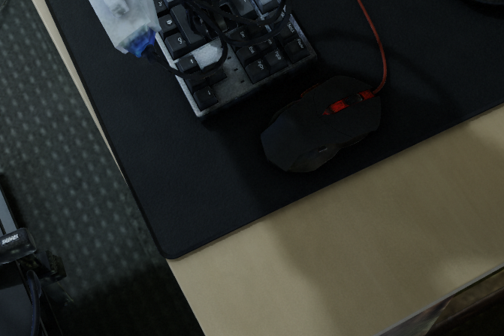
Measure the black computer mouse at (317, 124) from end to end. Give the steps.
Actual span: about 12.1 cm
Edge pixels: (266, 158), (371, 90)
Apparent span = sqrt((371 - 266)^2 + (158 - 90)^2) = 125 px
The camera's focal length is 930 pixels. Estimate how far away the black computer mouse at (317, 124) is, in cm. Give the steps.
Depth = focal length * actual span / apparent span = 930 * 12.1 / 125 = 90.0 cm
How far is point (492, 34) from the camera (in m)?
0.918
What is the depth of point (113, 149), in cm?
92.3
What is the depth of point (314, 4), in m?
0.960
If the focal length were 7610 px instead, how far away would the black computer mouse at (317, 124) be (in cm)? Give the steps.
Depth = focal length * actual span / apparent span = 7610 * 12.1 / 125 = 736.6 cm
